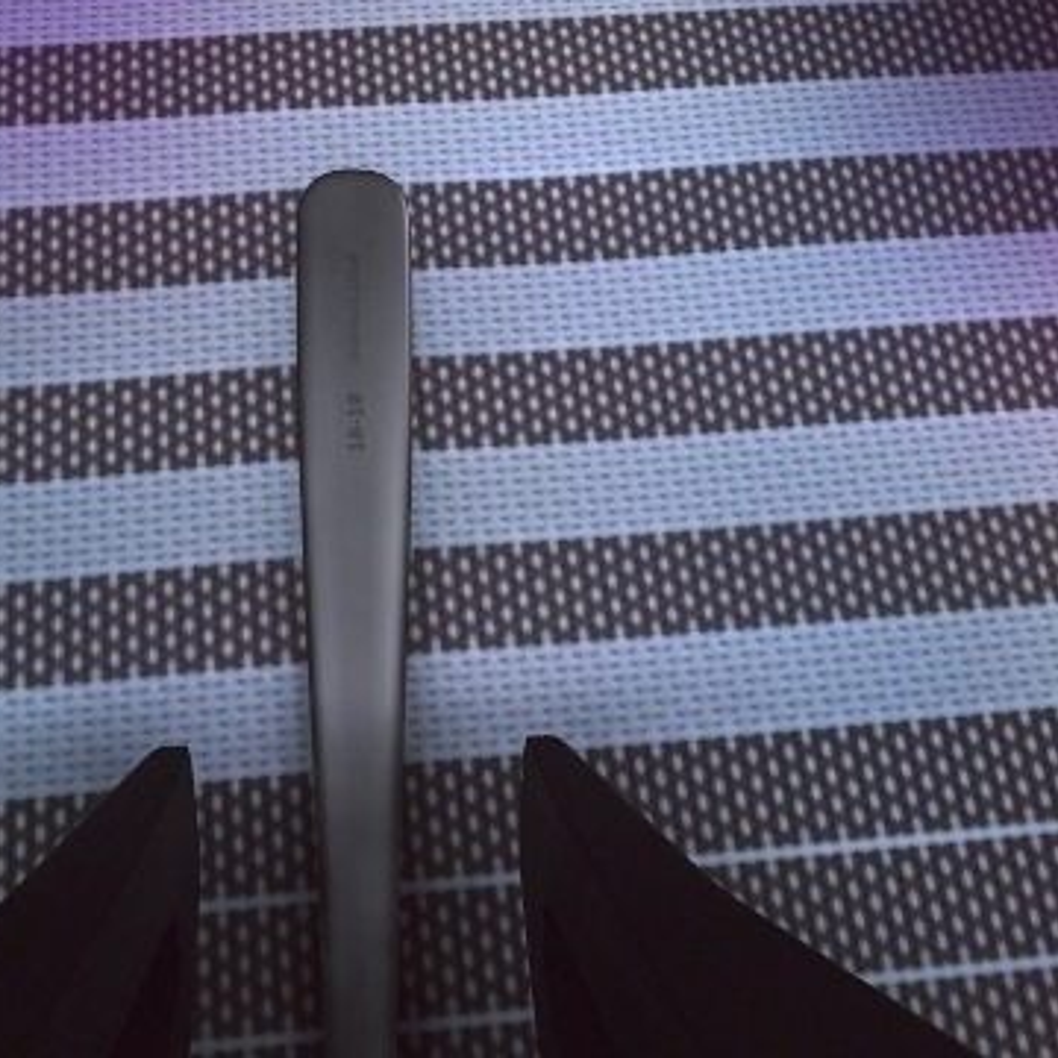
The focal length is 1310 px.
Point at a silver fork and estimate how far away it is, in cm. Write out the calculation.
Pixel: (360, 351)
Endpoints: (306, 612), (407, 612)
Size in the image = 407 − 306 = 101 px
Physical size ≈ 1.0 cm
Depth = focal length × physical size / size in the image = 1310 × 1.0 / 101 = 13.0 cm
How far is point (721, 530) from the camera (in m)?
0.143
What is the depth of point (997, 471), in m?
0.146
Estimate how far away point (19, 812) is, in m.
0.131
